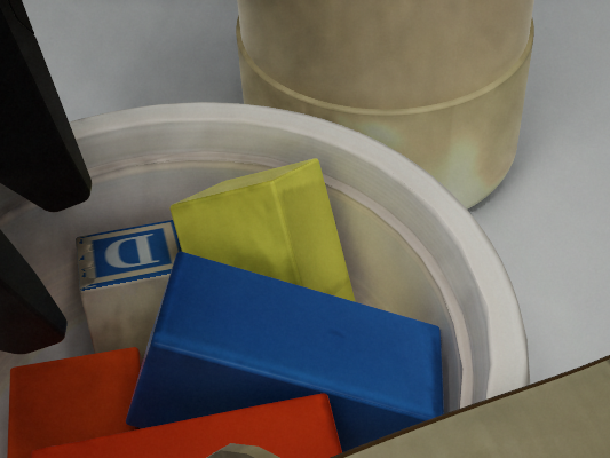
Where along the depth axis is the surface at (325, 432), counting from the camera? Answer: 18.7 cm
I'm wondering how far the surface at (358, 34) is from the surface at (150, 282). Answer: 8.5 cm
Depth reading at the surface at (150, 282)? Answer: 23.6 cm
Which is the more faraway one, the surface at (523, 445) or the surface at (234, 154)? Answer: the surface at (234, 154)
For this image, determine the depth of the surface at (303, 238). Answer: 22.9 cm
